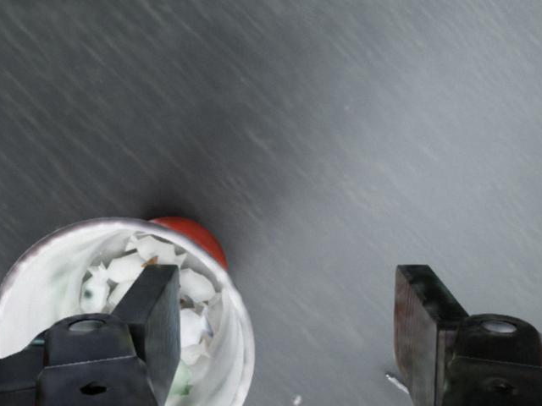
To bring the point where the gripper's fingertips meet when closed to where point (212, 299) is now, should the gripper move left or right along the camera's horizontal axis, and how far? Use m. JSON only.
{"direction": "left", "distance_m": 0.025}

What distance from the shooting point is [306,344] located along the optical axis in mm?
301

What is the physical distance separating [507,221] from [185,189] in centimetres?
14.5

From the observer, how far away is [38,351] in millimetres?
102

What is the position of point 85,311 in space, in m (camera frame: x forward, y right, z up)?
(0.238, -0.068, -0.040)

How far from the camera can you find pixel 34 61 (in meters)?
0.28

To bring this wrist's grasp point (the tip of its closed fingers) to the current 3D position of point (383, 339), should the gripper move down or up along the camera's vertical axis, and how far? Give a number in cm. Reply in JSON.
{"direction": "down", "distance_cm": 4.0}

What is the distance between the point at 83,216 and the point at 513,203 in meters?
0.19

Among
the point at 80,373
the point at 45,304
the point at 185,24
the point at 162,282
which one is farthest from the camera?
the point at 185,24

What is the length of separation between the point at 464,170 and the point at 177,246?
0.13 meters

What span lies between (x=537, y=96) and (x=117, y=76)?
183 millimetres

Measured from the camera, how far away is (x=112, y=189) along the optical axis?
29.1 centimetres

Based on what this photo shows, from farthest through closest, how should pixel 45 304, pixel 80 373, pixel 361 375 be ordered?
pixel 361 375
pixel 45 304
pixel 80 373

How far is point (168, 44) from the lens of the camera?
28.1 centimetres

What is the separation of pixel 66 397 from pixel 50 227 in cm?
24.2

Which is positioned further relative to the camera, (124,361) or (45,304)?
(45,304)

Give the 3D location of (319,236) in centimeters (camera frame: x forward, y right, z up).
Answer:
(29.4, 2.2, -1.5)

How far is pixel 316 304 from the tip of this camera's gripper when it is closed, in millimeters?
157

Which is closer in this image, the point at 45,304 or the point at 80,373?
the point at 80,373

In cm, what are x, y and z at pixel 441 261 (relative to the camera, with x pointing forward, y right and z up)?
(29.5, 7.7, -2.7)

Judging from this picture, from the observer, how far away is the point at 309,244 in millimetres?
294

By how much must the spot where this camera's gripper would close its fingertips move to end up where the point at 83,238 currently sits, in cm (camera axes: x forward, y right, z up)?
(6.8, -6.5, 1.2)

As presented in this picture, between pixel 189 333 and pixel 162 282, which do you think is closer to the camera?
pixel 162 282

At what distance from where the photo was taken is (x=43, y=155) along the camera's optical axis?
11.38 inches

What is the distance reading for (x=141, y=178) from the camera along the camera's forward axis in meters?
0.29

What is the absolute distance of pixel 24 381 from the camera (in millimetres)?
91

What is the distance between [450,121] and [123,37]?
0.15 meters
